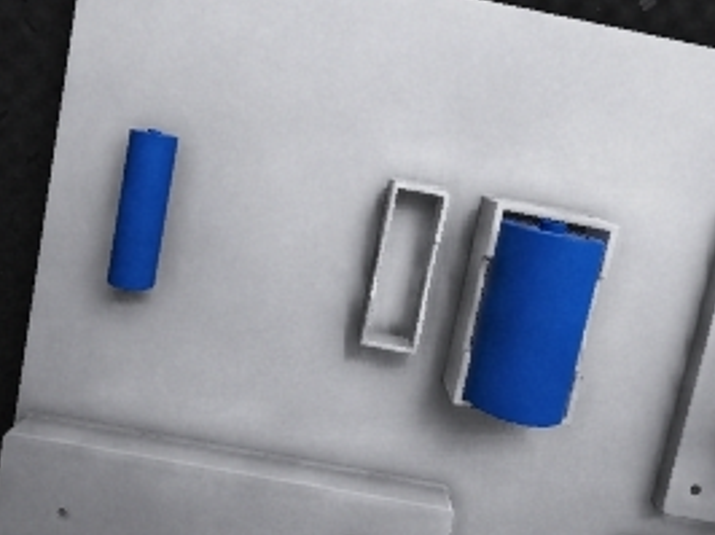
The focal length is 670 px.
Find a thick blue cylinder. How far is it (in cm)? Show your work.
Position in the image: (533, 278)
Opposite edges: (507, 421), (555, 221)
Span in pixels = √((555 − 507)² + (421 − 221)²) = 206 px
True span ≈ 6.2 cm
Distance from the camera = focal length × true span ÷ span in pixels = 670 × 6.2 ÷ 206 = 20.2 cm
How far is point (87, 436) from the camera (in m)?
0.222
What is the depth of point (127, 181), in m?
0.207
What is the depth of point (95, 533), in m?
0.220
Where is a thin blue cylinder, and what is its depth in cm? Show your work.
Position in the image: (141, 262)
Opposite edges: (130, 289), (155, 129)
Span in pixels = √((155 − 130)² + (289 − 129)²) = 162 px
True span ≈ 5.1 cm
Distance from the camera = focal length × true span ÷ span in pixels = 670 × 5.1 ÷ 162 = 21.1 cm
